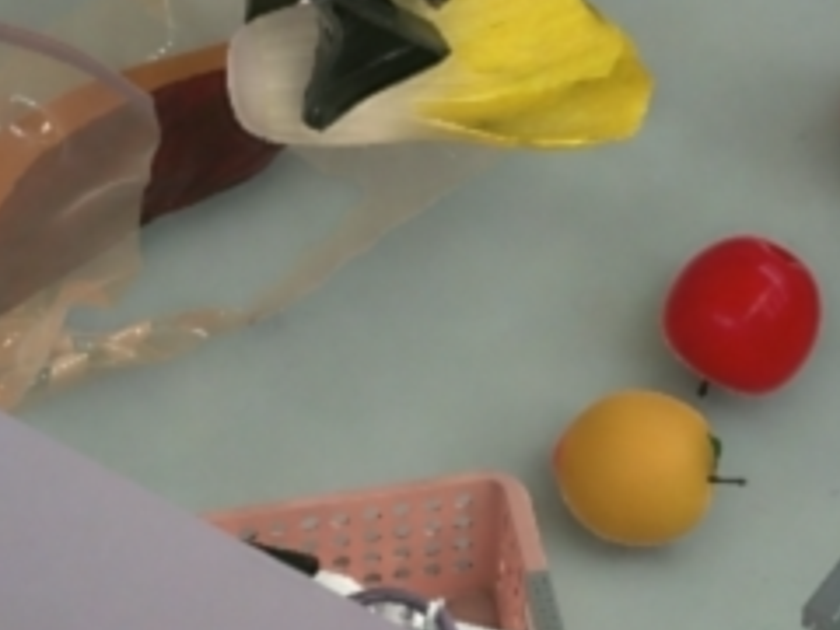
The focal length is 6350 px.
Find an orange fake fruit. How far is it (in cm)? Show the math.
Location: (649, 498)
Edges: (595, 400), (684, 534)
Apparent size = sqrt((684 - 595)^2 + (534 - 400)^2) = 161 px
Real size: about 7.8 cm
Distance from the camera = focal length * real size / apparent size = 6350 * 7.8 / 161 = 307.6 cm
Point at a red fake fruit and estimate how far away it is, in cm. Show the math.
Location: (736, 337)
Edges: (703, 250), (786, 384)
Apparent size = sqrt((786 - 703)^2 + (384 - 250)^2) = 158 px
Real size: about 7.8 cm
Distance from the camera = focal length * real size / apparent size = 6350 * 7.8 / 158 = 313.5 cm
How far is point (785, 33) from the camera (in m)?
3.334
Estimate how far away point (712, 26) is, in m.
3.339
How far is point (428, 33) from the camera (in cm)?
299.3
